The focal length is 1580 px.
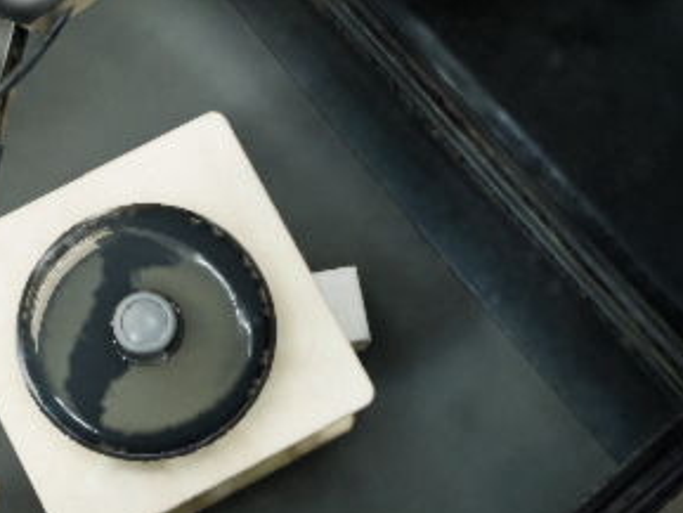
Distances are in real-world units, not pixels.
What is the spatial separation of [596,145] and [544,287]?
8.1 centimetres

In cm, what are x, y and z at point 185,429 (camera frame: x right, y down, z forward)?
(-6.6, 7.3, 66.9)

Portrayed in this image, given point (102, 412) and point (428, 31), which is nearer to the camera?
point (102, 412)

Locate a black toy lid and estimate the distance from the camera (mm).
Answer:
(180, 372), 672 mm

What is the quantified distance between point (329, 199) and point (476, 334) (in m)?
0.102

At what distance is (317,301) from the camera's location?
69.8 cm

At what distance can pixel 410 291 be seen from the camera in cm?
81.5

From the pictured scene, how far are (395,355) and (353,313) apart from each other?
0.154 ft

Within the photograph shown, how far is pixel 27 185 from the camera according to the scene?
81.5 cm

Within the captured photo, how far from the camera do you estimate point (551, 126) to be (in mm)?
840

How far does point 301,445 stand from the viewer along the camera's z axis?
2.567 ft

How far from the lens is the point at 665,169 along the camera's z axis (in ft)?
2.751

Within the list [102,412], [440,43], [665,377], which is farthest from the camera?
[440,43]

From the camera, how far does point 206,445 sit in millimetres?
673

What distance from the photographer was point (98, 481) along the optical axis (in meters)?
0.676

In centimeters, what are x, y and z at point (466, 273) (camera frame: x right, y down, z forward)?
(6.4, 0.9, 82.0)

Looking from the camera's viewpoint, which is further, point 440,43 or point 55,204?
point 440,43

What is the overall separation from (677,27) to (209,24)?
0.249 meters
